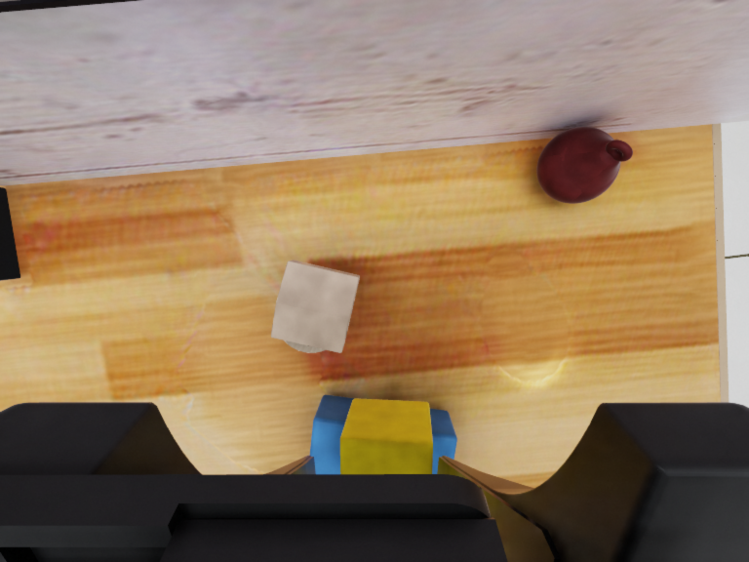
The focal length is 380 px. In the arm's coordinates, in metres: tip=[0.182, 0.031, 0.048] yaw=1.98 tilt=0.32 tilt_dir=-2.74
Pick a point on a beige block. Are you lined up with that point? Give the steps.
Beige block: pixel (324, 298)
Spot straight below the gripper: (375, 442)
Gap right in the image ≈ -0.019 m
Gap up in the image ≈ 0.066 m
Image right, in the arm's axes = (cos(yaw), sin(yaw)) = (cos(1.98), sin(1.98)) = (-0.398, 0.917)
Image up, in the arm's axes = (-sin(yaw), cos(yaw)) = (-0.917, -0.398)
Move = gap right · image right + gap up · image up = -0.019 · (-0.398, 0.917) + 0.066 · (-0.917, -0.398) = (-0.053, -0.044) m
New position = tip + move = (0.182, 0.031) + (-0.053, -0.044) = (0.129, -0.013) m
Length of the move = √((-0.053)² + (-0.044)²) = 0.069 m
Lined up (within 0.02 m)? 0.069 ≥ 0.02, so no
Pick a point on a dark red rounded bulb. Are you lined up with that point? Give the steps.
Dark red rounded bulb: pixel (583, 169)
Spot straight below the gripper: (375, 442)
Gap right in the image ≈ 0.083 m
Gap up in the image ≈ 0.116 m
Image right, in the arm's axes = (cos(yaw), sin(yaw)) = (cos(1.98), sin(1.98)) = (-0.398, 0.917)
Image up, in the arm's axes = (-sin(yaw), cos(yaw)) = (-0.917, -0.398)
Move = gap right · image right + gap up · image up = 0.083 · (-0.398, 0.917) + 0.116 · (-0.917, -0.398) = (-0.139, 0.030) m
New position = tip + move = (0.182, 0.031) + (-0.139, 0.030) = (0.043, 0.061) m
Length of the move = √((-0.139)² + 0.030²) = 0.142 m
Lined up (within 0.02 m)? 0.142 ≥ 0.02, so no
